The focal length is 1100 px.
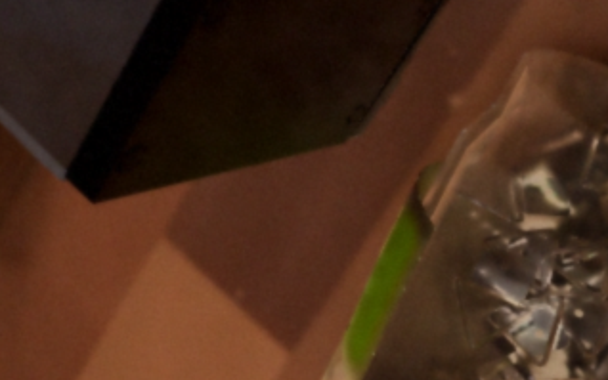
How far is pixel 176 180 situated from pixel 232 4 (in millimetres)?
37

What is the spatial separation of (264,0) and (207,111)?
2.1 cm

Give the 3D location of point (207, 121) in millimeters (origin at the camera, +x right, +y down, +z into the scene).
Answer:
(-15, -11, 173)

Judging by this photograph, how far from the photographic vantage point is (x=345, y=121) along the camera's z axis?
0.218 m

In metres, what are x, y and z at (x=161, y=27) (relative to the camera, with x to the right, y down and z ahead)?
(-0.019, -0.022, 0.152)

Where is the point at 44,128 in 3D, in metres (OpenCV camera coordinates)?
(-0.038, -0.009, 0.166)

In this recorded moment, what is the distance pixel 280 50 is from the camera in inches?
6.89

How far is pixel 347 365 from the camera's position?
0.900ft

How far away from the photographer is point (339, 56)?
7.64 inches

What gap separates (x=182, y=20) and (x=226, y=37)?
11mm

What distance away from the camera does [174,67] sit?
6.07 inches

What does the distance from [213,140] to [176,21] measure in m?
0.033

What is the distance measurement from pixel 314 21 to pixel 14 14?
46mm

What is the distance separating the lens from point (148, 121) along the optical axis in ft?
0.522

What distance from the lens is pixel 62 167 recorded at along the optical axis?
16.5cm

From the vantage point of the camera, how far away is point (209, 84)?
16.5cm

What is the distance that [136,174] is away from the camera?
168 millimetres
